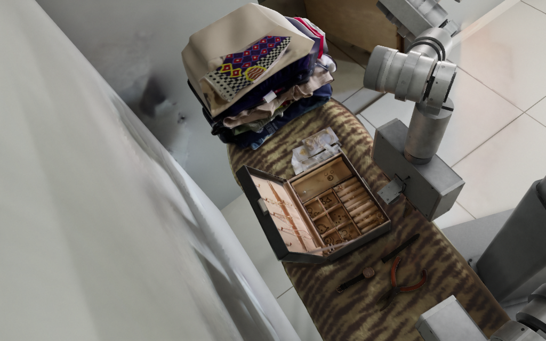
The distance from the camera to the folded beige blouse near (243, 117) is 39.1 inches.
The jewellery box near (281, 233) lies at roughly 30.3 inches from the camera.
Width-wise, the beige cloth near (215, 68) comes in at 7.4 inches.
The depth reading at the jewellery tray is 34.7 inches.
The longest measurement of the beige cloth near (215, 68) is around 10.7 inches.
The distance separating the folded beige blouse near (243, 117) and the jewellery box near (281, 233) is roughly 13.7 inches.
